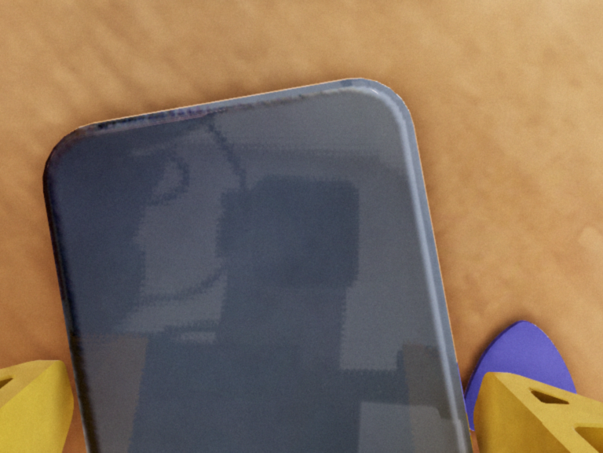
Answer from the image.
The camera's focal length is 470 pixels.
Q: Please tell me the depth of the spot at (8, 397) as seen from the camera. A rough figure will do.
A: Its depth is about 7 cm.
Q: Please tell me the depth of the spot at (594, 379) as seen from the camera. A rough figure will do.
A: Its depth is about 13 cm.
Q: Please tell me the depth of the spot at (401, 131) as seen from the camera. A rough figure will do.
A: Its depth is about 9 cm.
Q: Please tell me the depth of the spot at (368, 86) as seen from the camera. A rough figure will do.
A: Its depth is about 9 cm.
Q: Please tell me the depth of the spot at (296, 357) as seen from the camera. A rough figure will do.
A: Its depth is about 9 cm.
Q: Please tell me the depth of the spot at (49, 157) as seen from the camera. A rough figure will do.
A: Its depth is about 9 cm.
